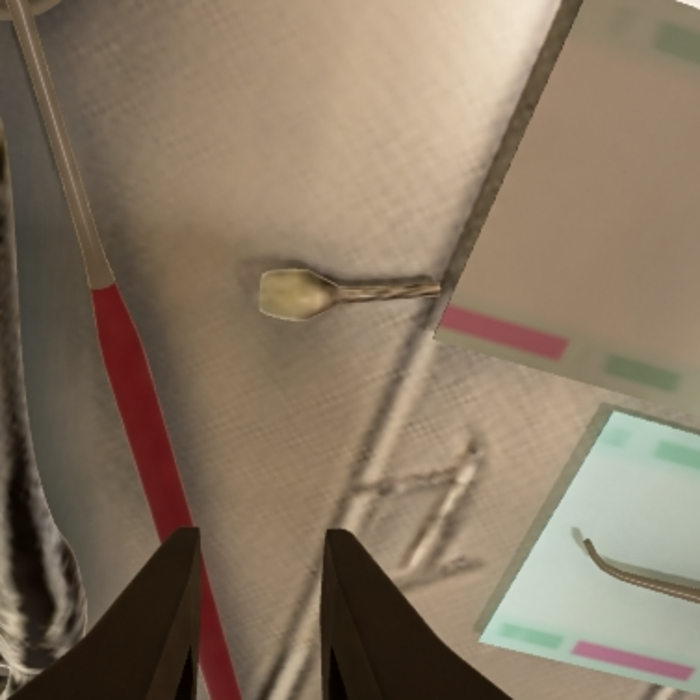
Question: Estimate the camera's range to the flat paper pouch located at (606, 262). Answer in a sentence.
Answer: The flat paper pouch located at (606, 262) appears at a camera distance of 12.5 centimeters.

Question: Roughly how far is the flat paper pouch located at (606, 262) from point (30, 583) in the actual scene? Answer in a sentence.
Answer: A straight line from the flat paper pouch located at (606, 262) to point (30, 583) would be 9.4 centimeters long.

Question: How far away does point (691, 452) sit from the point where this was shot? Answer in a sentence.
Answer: Relative to the camera, point (691, 452) sits at a depth of 14.1 centimeters.

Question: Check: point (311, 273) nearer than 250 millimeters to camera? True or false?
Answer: true

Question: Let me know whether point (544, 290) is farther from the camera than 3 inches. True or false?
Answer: true

